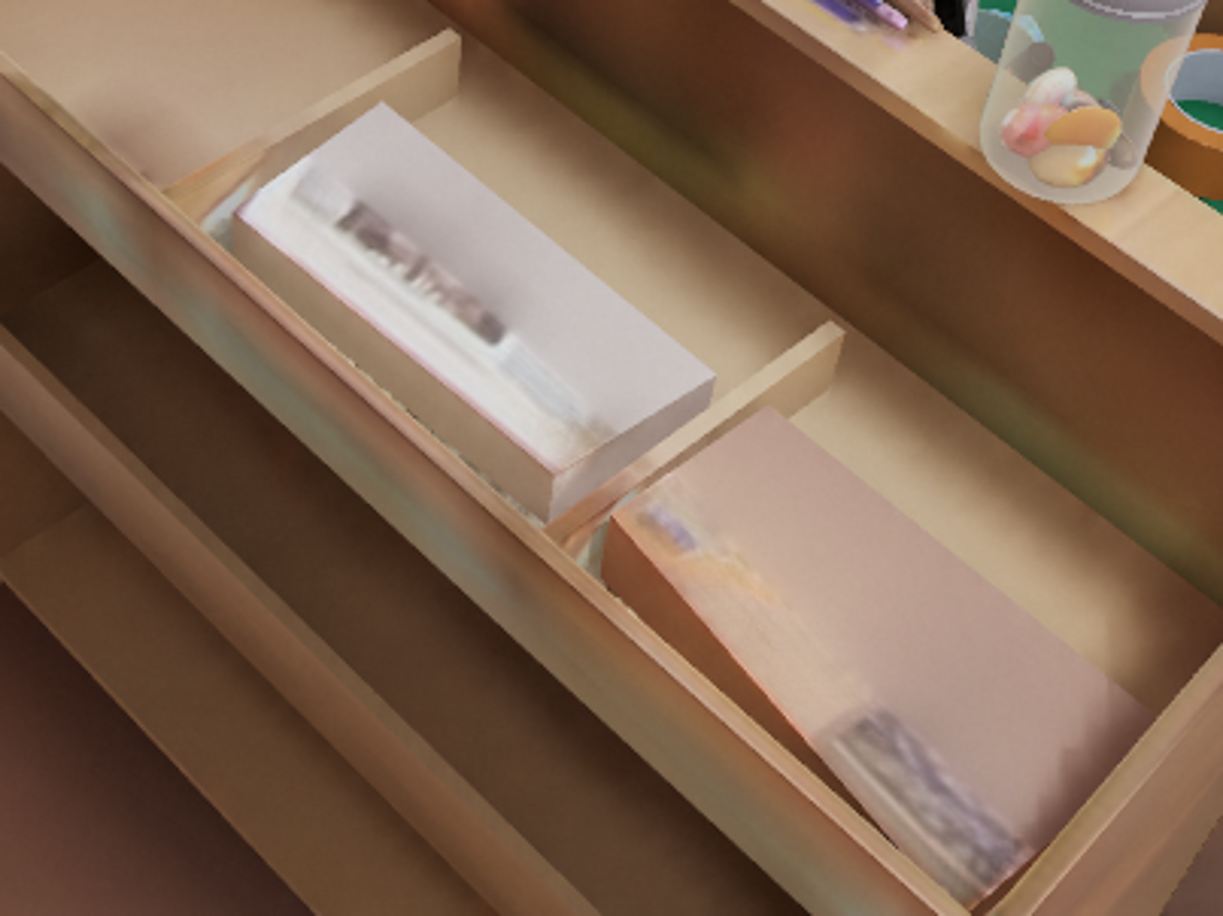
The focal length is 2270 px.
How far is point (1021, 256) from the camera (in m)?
1.277
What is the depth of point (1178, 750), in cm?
109.1
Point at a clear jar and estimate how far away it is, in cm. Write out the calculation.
Location: (1054, 116)
Edge pixels: (998, 63), (1160, 115)
Apparent size = √((1160 - 998)² + (115 - 63)²) = 170 px
True size ≈ 8.3 cm
Distance from the camera = focal length · true size / apparent size = 2270 · 8.3 / 170 = 110.8 cm
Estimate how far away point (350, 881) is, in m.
1.844
